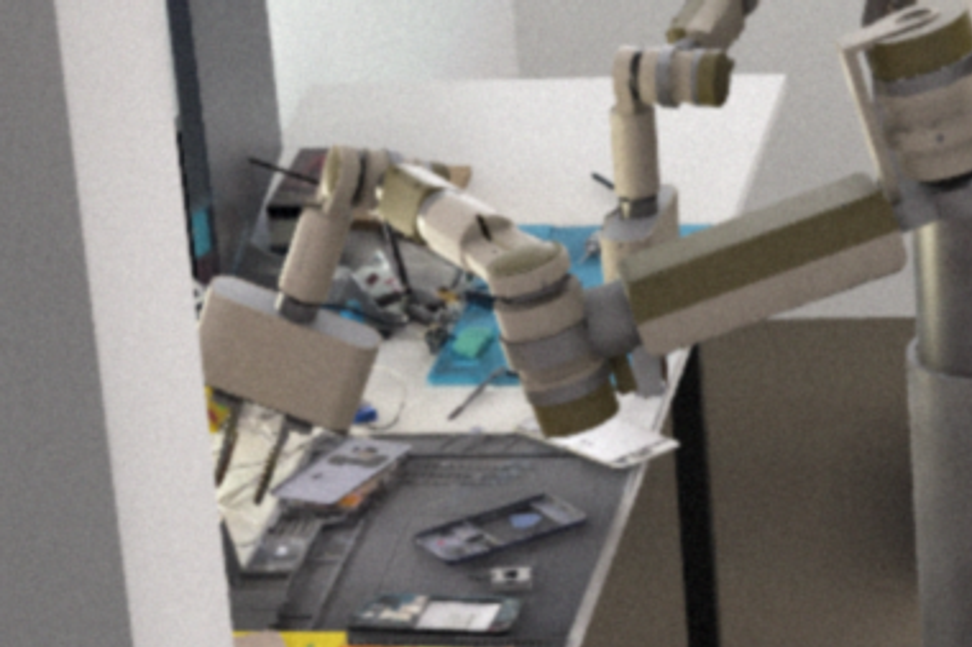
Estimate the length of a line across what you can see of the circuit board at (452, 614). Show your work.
Physical size ≈ 14.4 cm
Endpoints: (353, 611), (518, 617)
Size in pixels = sqrt((518 - 353)^2 + (617 - 611)^2) = 165 px
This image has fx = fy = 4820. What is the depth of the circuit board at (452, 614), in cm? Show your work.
Depth = focal length * physical size / size in pixels = 4820 * 14.4 / 165 = 420.7 cm
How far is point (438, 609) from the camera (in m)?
4.101
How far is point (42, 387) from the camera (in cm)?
301.0
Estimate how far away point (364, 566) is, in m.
4.203
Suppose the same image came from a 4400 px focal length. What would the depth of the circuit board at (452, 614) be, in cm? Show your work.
Depth = focal length * physical size / size in pixels = 4400 * 14.4 / 165 = 384.0 cm
